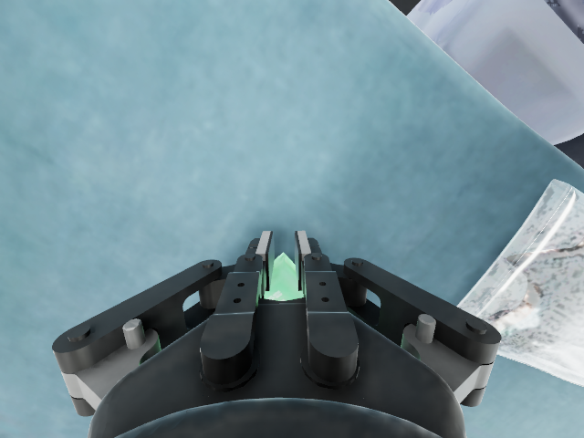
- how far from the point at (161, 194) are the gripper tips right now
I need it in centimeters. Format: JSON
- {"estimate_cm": 9.2}
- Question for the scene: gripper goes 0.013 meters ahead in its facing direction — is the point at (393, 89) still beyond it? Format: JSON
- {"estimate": true}
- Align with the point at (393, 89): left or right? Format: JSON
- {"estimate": "right"}
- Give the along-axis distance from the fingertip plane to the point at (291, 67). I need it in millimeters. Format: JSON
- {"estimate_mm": 23}
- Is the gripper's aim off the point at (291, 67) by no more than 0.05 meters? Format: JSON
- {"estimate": false}
